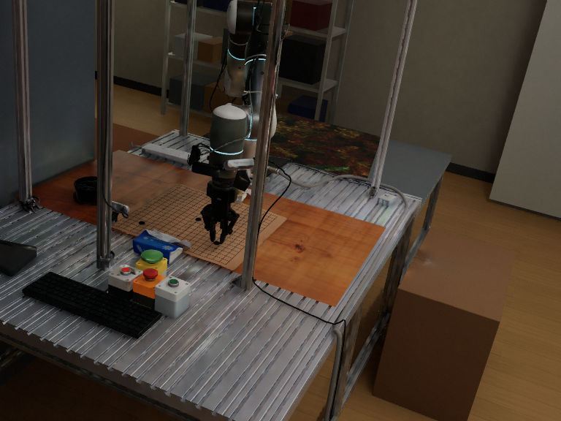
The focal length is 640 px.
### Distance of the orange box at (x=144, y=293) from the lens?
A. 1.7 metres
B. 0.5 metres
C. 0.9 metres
A.

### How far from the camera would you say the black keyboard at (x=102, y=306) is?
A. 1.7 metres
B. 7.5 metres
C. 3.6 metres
A.

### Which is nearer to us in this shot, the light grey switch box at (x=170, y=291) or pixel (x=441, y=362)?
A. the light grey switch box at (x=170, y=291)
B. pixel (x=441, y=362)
A.

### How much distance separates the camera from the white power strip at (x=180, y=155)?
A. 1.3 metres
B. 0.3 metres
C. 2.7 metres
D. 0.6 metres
C.

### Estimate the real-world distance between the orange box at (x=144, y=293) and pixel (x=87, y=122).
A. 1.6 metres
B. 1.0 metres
B.

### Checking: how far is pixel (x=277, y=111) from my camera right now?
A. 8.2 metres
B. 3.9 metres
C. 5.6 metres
B.

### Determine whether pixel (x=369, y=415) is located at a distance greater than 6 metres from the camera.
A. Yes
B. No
B.

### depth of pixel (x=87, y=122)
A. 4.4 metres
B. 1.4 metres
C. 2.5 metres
C.

